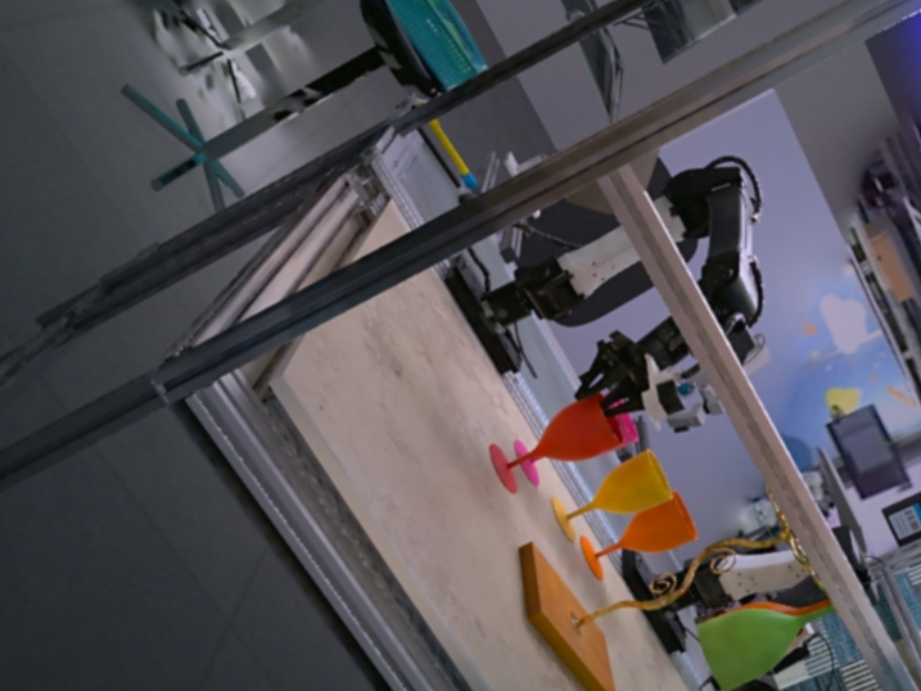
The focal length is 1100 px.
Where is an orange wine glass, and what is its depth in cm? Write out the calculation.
Location: (664, 518)
Edge pixels: (588, 562), (688, 513)
Apparent span = sqrt((688 - 588)**2 + (562 - 513)**2) = 111 px
True span ~ 17.9 cm
Depth = focal length * true span / apparent span = 1100 * 17.9 / 111 = 177.4 cm
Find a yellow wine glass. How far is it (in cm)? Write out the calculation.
Location: (637, 483)
Edge pixels: (558, 524), (662, 472)
Apparent span = sqrt((662 - 558)**2 + (524 - 472)**2) = 116 px
True span ~ 18.1 cm
Depth = focal length * true span / apparent span = 1100 * 18.1 / 116 = 171.6 cm
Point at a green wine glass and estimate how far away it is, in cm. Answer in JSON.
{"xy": [741, 641], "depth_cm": 126.4}
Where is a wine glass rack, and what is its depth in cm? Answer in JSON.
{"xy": [587, 649], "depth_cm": 140.9}
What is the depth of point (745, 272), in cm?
150.3
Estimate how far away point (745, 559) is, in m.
1.859
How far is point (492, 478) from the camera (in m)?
1.446
